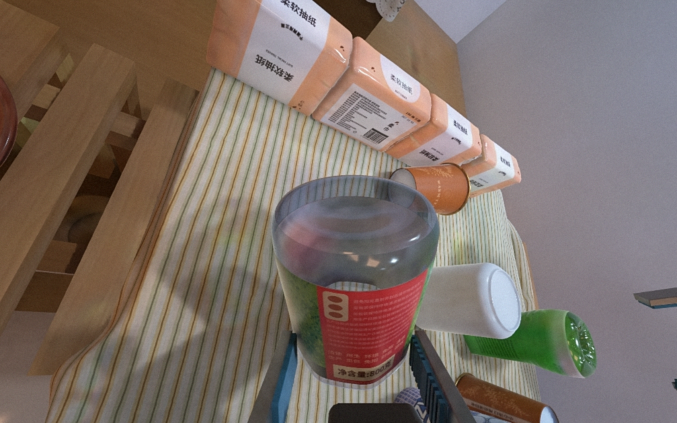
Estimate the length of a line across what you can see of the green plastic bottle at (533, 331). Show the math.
Physical size ≈ 6.5 cm
Edge pixels: (526, 363), (539, 309)
Size in pixels = sqrt((539 - 526)^2 + (363 - 309)^2) = 56 px
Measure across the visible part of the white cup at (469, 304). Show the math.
Physical size ≈ 7.3 cm
Edge pixels: (466, 335), (475, 263)
Size in pixels = sqrt((475 - 466)^2 + (335 - 263)^2) = 73 px
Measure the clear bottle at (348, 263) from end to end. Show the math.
Physical size ≈ 12.5 cm
Edge pixels: (324, 383), (366, 175)
Size in pixels = sqrt((366 - 324)^2 + (383 - 175)^2) = 212 px
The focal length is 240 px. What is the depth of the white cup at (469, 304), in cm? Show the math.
Depth = focal length * physical size / size in pixels = 240 * 7.3 / 73 = 24.0 cm
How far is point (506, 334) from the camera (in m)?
0.230
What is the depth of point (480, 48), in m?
1.386
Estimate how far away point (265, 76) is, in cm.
24.1
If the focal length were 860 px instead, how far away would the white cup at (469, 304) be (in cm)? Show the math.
Depth = focal length * physical size / size in pixels = 860 * 7.3 / 73 = 86.0 cm
